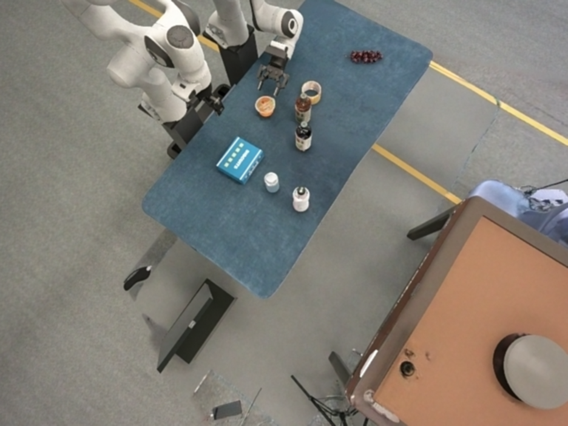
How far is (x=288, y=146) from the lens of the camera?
1437 millimetres

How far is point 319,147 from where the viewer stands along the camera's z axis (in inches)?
56.26

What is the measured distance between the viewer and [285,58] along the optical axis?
1309 mm

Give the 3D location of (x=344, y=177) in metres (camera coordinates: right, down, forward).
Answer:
(0.265, -0.158, 1.389)

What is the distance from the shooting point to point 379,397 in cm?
115.0

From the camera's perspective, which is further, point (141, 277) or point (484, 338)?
point (141, 277)

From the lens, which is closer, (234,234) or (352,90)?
(234,234)

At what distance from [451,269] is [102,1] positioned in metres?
1.471

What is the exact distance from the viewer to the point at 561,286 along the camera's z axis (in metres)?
1.219

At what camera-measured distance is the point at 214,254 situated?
1327mm

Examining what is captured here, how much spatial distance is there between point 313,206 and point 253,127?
0.470 metres

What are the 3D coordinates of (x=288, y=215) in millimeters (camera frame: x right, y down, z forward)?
(21, 11, 1356)

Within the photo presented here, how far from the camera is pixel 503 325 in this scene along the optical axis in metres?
1.193

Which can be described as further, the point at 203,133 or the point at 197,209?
the point at 203,133

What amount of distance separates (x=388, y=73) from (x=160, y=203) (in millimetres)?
1225

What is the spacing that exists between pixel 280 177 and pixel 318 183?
16.9cm

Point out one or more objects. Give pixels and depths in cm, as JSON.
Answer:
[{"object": "blue box", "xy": [233, 164], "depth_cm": 137.0}, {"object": "pink drink bottle", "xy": [302, 200], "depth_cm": 120.2}, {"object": "dark brown bottle", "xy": [305, 146], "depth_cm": 137.5}, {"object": "reddish brown bottle", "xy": [303, 106], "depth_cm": 132.2}]

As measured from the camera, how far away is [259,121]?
4.834 ft
